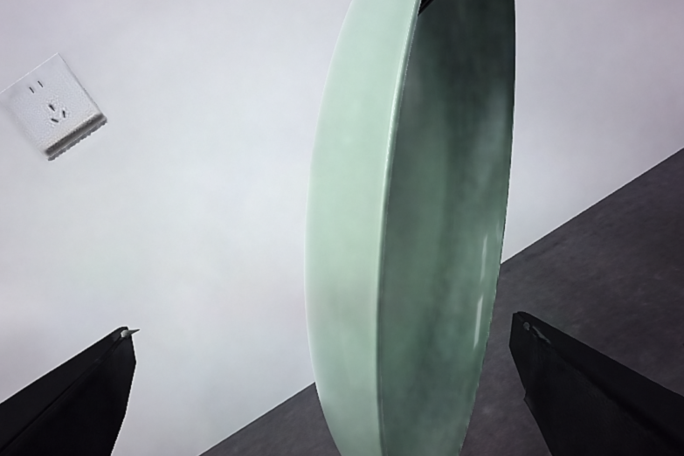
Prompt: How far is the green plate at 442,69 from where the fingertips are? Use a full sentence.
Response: Distance from the claw tips to the green plate is estimated at 145 millimeters.

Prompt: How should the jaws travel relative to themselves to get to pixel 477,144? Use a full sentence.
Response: To bring the fingertips to pixel 477,144, the gripper must move 80 millimeters right, 11 millimeters up and 151 millimeters forward.

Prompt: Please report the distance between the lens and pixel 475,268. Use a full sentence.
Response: The photo places pixel 475,268 at a depth of 265 millimeters.

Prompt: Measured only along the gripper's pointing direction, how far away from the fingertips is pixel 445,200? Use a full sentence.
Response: Pixel 445,200 lies ahead of the gripper tips, along the gripper axis, by 133 millimeters.

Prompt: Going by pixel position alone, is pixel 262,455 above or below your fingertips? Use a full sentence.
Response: Pixel 262,455 appears below the fingertips in the picture.

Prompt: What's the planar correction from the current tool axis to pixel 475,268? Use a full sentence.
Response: In the gripper's own frame, pointing the fingers straight at pixel 475,268 calls for a shift of 82 millimeters right and 47 millimeters down.

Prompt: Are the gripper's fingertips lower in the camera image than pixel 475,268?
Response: Yes.

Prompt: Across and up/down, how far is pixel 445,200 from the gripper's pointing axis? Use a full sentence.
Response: To center pixel 445,200 on the tool axis, the gripper moves 63 millimeters right and 12 millimeters down.

